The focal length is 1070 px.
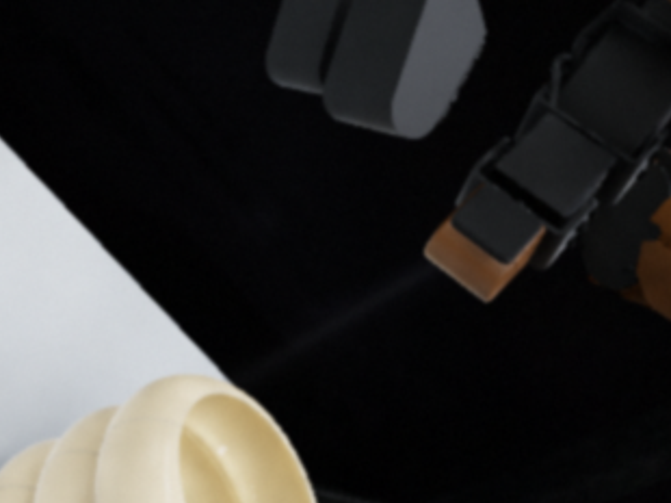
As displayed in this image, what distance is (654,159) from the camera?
367 mm

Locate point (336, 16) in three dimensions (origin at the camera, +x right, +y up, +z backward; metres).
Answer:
(0.000, 0.051, -0.230)

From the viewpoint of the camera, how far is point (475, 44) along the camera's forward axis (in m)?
0.214

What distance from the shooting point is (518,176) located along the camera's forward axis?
1.127 feet

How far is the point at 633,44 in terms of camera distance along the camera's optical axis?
370 millimetres

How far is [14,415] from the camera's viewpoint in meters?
0.446

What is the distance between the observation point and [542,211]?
1.123ft

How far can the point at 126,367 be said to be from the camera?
52.6 centimetres

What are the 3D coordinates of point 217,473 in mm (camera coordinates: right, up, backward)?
(-49, -91, -451)

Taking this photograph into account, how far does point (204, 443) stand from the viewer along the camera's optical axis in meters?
0.438

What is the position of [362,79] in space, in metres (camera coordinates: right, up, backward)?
(0.005, 0.034, -0.213)

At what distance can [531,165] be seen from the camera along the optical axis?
347mm
